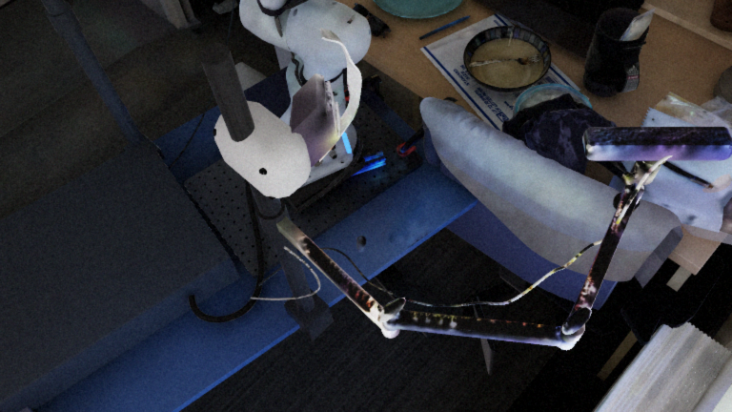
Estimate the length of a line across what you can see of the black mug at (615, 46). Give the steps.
Real size ≈ 19.6 cm
Edges: (607, 97), (623, 7)
Apparent size = √((623 − 607)² + (97 − 7)²) = 91 px
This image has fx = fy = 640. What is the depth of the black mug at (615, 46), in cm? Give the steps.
Distance = focal length × real size / apparent size = 640 × 19.6 / 91 = 137.8 cm
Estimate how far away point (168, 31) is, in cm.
280.4
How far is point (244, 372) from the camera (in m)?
1.97
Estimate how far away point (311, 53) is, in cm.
111.0
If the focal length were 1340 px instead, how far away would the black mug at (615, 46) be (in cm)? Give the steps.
Distance = focal length × real size / apparent size = 1340 × 19.6 / 91 = 288.6 cm
